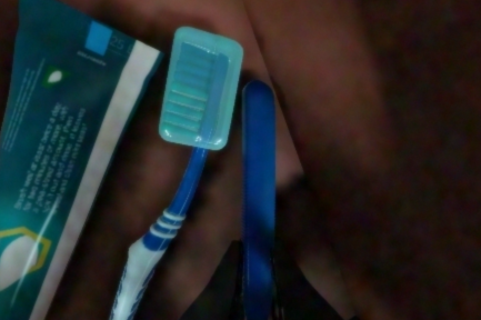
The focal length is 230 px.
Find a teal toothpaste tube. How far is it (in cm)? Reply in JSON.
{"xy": [74, 100], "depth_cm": 6.4}
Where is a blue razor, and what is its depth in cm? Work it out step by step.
Location: (258, 93)
Endpoints: (241, 225), (274, 225)
Apparent span = 274 − 241 = 33 px
Actual span ≈ 1.2 cm
Distance from the camera = focal length × actual span ÷ apparent span = 230 × 1.2 ÷ 33 = 8.4 cm
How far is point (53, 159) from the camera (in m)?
0.06
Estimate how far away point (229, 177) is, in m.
0.10
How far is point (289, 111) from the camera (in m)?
0.09
